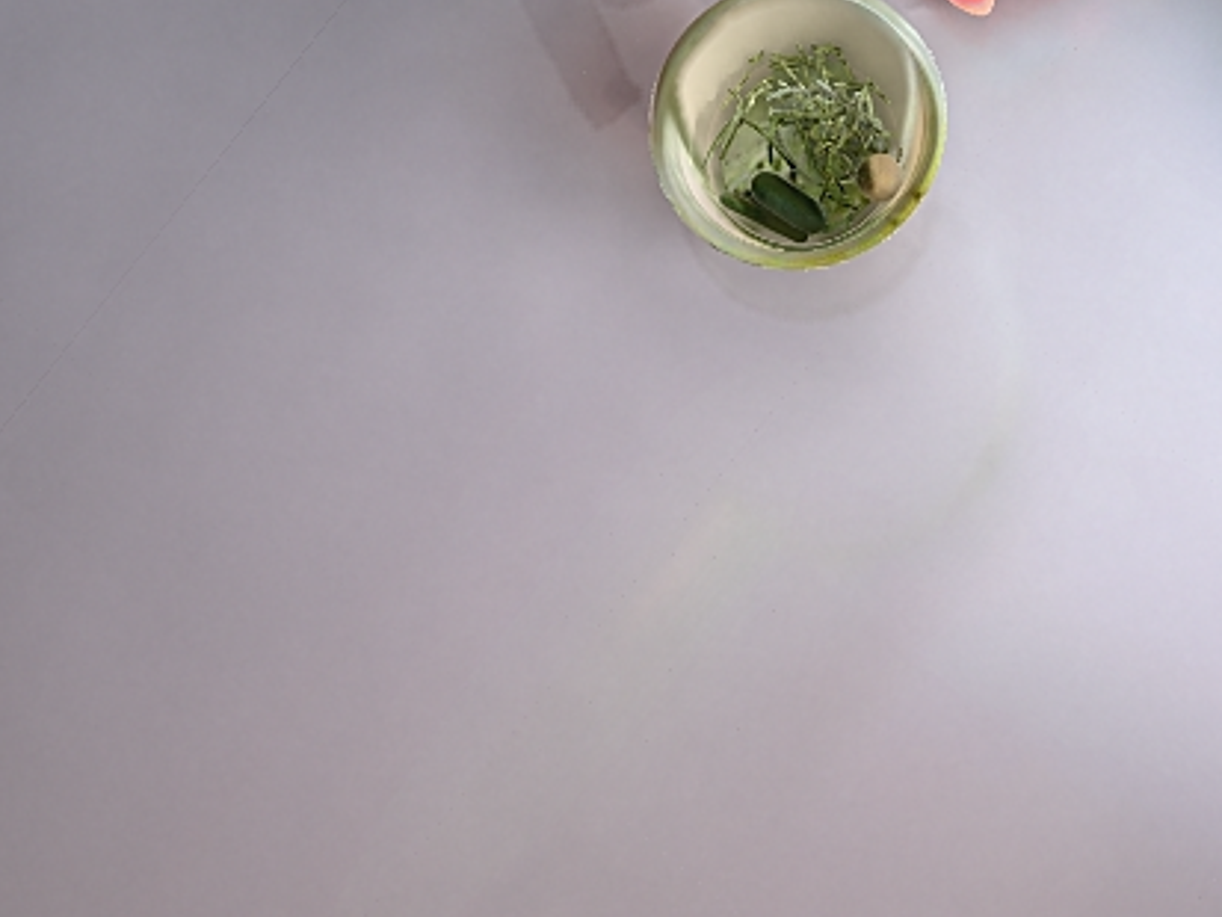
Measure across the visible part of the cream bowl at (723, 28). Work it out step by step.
Real size ≈ 36.0 cm
Edge pixels: (692, 229), (903, 17)
Size in the image = √((903 - 692)² + (229 - 17)²) = 299 px
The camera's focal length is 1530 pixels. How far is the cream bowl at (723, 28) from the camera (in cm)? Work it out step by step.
Depth = focal length · real size / size in the image = 1530 · 36.0 / 299 = 184.2 cm
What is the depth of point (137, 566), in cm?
203.1
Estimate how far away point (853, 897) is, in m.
1.93
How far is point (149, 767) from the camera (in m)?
2.01
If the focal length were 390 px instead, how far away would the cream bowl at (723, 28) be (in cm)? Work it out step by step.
Depth = focal length · real size / size in the image = 390 · 36.0 / 299 = 47.0 cm
